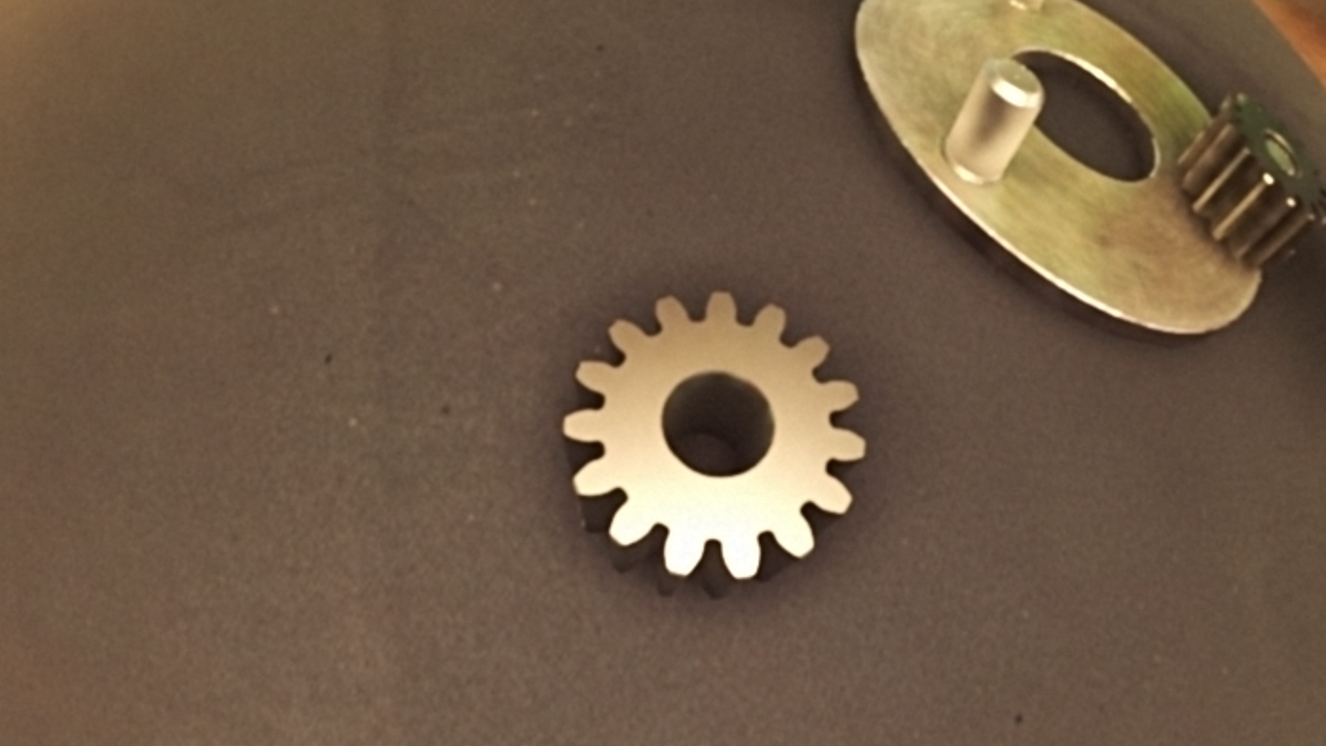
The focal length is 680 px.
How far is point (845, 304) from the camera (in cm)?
12.5
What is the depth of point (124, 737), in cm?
9.7
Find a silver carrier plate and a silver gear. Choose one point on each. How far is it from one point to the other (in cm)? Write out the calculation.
Silver carrier plate: pixel (1123, 240), depth ≈ 12.0 cm
Silver gear: pixel (712, 371), depth ≈ 9.3 cm
Offset in the image plane ≈ 11.3 cm
Depth offset = 12.0 - 9.3 = 2.7 cm
Distance = √(offset in the image plane² + depth offset²) = √(11.3² + 2.7²) = 11.6 cm
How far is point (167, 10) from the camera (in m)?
0.190
